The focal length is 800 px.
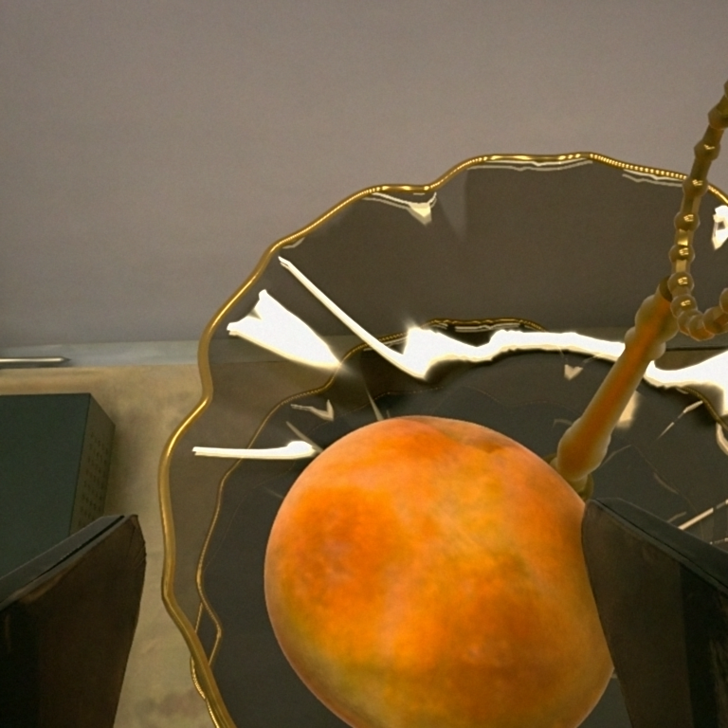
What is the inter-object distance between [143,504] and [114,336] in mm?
114

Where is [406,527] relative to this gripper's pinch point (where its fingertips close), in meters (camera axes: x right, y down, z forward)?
(0.007, 0.005, 0.002)

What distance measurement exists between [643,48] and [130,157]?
21.7 centimetres

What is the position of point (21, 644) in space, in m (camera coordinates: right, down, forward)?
(-0.043, 0.035, 0.101)

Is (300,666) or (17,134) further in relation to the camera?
(17,134)

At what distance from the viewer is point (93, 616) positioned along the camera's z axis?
124 millimetres

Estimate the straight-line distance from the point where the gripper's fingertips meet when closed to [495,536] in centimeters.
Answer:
2.4

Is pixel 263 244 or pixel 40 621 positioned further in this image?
pixel 263 244

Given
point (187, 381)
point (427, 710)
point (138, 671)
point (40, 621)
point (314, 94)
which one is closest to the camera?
point (40, 621)

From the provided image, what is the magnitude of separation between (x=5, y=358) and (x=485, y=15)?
34.4 centimetres

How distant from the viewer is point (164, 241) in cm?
40.7

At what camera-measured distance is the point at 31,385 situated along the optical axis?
0.466 metres

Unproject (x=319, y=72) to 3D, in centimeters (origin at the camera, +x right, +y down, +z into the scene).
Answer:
(-1.7, -11.4, 31.5)

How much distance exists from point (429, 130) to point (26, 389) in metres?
0.279

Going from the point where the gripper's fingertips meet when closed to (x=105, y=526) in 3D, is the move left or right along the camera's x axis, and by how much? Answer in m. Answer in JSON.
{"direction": "left", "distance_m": 0.044}

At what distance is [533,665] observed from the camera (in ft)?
0.437

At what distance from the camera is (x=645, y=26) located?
0.983 ft

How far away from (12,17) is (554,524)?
0.868ft

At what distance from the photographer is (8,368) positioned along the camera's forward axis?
0.489 meters

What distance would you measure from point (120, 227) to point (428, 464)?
0.958 ft

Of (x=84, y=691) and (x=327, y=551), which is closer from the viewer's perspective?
(x=84, y=691)

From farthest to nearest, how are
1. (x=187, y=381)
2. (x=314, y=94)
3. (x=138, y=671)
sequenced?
(x=187, y=381), (x=138, y=671), (x=314, y=94)

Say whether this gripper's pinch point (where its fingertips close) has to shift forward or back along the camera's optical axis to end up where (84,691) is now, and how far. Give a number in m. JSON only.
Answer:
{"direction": "back", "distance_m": 0.021}

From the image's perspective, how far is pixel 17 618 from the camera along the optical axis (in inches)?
3.95

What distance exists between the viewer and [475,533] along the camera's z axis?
0.470 ft

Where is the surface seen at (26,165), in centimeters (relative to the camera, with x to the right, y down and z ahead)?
(-15.0, -8.8, 35.6)

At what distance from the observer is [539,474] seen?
0.510ft
